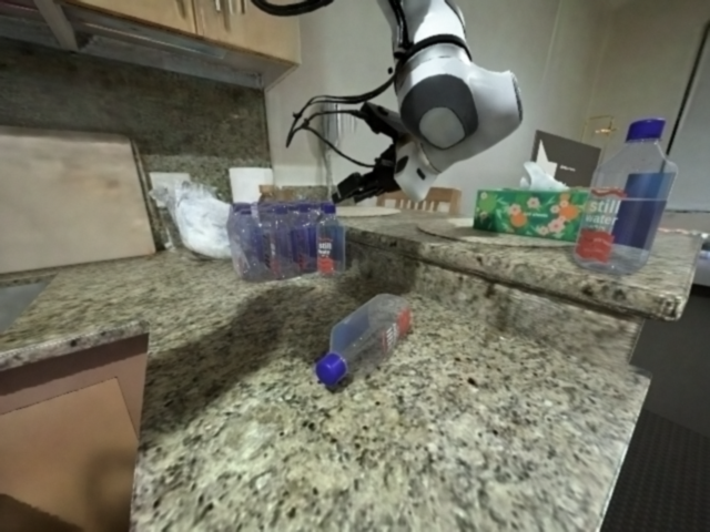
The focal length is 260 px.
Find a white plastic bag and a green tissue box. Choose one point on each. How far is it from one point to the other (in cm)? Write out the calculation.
White plastic bag: pixel (195, 215), depth ≈ 75.2 cm
Green tissue box: pixel (508, 215), depth ≈ 56.8 cm
Offset across the image ≈ 79.2 cm
Depth offset = 75.2 - 56.8 = 18.4 cm
Total distance = √(offset across the image² + depth offset²) = √(79.2² + 18.4²) = 81.3 cm
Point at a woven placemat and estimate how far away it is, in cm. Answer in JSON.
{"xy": [448, 227], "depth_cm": 65.3}
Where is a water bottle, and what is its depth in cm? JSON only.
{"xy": [636, 185], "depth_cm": 29.8}
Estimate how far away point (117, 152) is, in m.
0.801
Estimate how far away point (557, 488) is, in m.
0.205
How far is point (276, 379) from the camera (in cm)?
32.1
